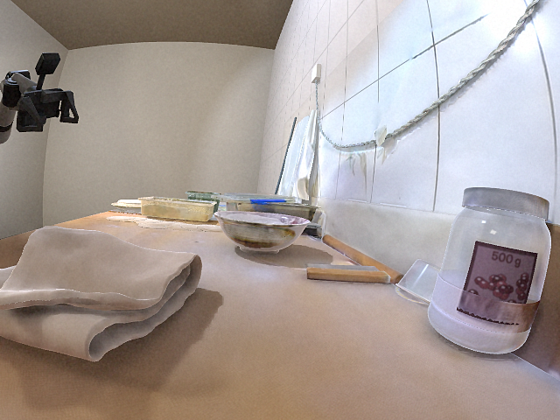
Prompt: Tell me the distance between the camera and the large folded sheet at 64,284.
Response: 18.6 cm.

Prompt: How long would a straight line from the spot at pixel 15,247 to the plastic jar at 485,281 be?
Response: 72.2 cm.

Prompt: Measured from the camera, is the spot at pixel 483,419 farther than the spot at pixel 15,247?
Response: No.

